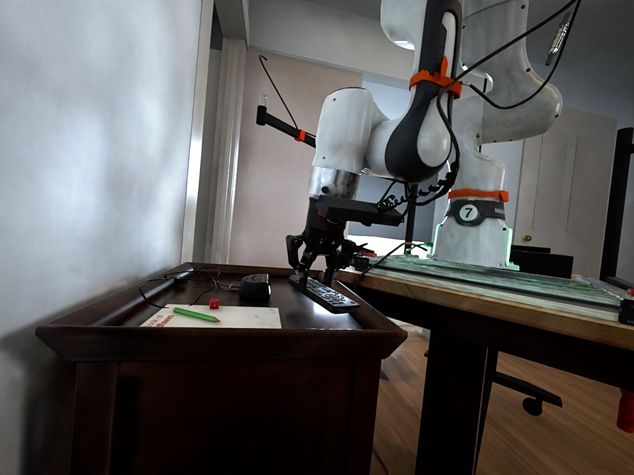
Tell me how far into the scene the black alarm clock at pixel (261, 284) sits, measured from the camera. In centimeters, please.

51 centimetres.

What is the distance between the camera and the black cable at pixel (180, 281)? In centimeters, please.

57 centimetres.

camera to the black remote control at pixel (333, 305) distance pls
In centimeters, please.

38 centimetres.

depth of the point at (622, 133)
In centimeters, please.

70 centimetres.

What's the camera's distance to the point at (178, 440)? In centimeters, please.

32 centimetres.

